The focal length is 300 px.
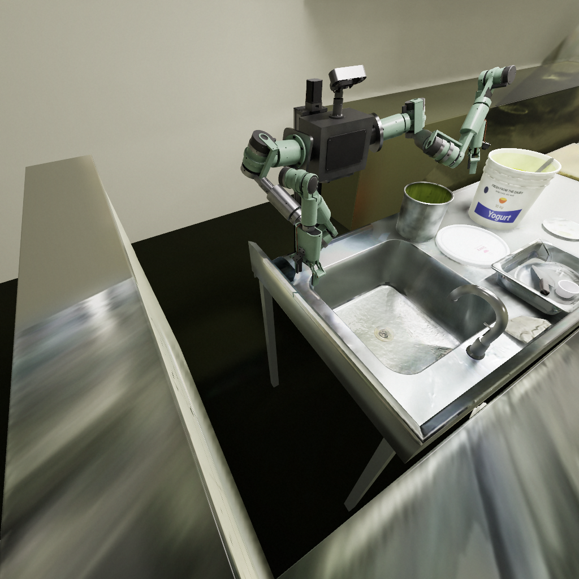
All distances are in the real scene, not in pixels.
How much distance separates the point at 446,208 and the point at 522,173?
299mm

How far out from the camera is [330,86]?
1168mm

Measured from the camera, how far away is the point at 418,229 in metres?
1.229

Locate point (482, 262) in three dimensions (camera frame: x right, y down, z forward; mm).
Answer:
(751, -107, 1154)

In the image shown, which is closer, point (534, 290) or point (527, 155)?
point (534, 290)

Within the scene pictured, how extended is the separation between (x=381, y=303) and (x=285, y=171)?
2.658ft

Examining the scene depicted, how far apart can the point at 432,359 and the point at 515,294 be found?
36.7 cm

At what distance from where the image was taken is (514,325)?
3.058ft

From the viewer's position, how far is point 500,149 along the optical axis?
1294mm

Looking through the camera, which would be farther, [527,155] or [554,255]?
[527,155]

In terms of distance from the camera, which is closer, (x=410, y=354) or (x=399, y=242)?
(x=410, y=354)

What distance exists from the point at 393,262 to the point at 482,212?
0.442 metres

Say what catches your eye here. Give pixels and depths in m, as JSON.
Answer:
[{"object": "silver sink tap spout", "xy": [496, 332], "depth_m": 0.779}, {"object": "round white disc", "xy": [472, 240], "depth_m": 1.249}, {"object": "steel container", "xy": [428, 206], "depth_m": 1.150}, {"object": "white bucket", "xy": [493, 199], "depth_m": 1.259}, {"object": "small white plate", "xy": [562, 227], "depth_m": 1.331}]

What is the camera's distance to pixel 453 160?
43.80 inches

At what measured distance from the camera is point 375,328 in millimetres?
1284

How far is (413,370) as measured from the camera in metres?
1.134

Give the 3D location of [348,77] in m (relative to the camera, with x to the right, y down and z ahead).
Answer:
(0.219, -0.783, 1.098)

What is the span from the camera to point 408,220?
48.47 inches
